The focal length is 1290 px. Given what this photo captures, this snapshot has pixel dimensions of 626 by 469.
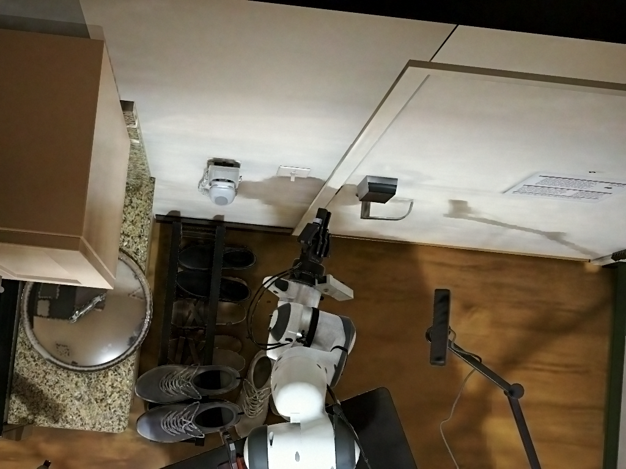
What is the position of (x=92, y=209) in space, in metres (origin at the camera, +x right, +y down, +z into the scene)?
(-0.320, -0.036, 1.873)

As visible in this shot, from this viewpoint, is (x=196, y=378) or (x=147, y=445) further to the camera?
(x=147, y=445)

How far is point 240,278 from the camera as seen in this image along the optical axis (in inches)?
158.60

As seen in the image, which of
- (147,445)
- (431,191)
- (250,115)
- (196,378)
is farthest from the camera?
(147,445)

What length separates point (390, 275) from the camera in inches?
160.39

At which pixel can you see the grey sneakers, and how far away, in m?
(197, 382), 3.630 m

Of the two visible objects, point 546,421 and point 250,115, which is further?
point 546,421

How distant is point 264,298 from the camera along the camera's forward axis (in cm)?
402.9

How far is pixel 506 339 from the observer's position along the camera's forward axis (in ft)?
13.41

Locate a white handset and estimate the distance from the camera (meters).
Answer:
(225, 189), 2.775 meters

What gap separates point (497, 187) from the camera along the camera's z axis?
2.89 meters

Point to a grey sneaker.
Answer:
[197, 419]

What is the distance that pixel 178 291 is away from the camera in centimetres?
399.2

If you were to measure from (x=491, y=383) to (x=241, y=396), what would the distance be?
789 millimetres

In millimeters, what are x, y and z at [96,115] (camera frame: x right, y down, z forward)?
(-300, -166, 1799)

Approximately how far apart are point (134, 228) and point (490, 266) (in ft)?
4.56

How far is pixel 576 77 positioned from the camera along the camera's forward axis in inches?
72.78

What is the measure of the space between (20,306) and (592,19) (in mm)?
1836

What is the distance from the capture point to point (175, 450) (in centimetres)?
395.3

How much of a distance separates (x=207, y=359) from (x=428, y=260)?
0.83 metres
